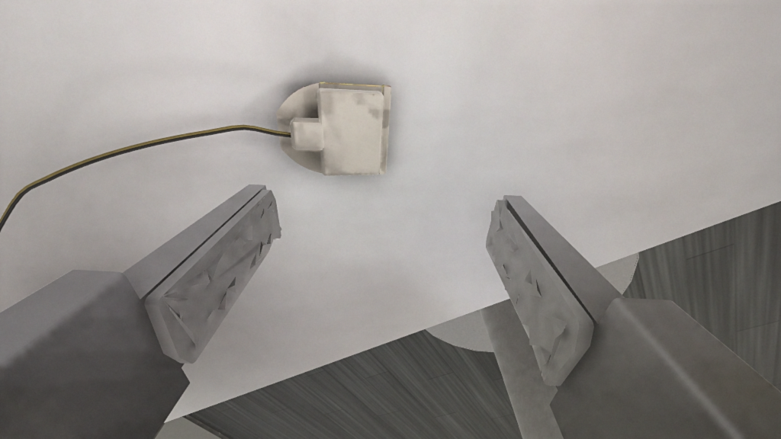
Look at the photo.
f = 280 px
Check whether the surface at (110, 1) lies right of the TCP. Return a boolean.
false
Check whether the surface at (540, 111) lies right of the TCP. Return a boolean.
true
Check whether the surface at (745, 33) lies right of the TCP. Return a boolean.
true
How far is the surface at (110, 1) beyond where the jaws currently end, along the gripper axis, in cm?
About 5.4 centimetres.
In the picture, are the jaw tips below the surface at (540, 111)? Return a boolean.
True.
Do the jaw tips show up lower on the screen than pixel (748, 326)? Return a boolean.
False.
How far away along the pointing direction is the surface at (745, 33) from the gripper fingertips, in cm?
About 5.3 centimetres, forward only.
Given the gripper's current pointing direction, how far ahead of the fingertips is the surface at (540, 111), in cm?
Around 5.3 centimetres forward.
